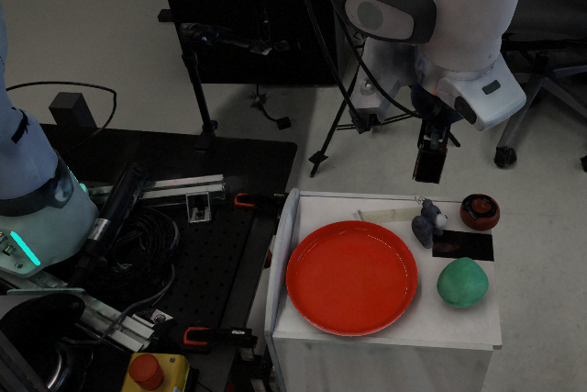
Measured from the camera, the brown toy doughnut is 90.2 cm away.
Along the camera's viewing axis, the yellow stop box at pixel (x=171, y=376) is 80.5 cm out.
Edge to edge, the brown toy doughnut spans 5.9 cm.
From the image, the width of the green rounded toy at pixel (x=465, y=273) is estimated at 6.6 cm.
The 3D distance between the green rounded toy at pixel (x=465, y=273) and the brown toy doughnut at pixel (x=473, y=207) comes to 14.8 cm.
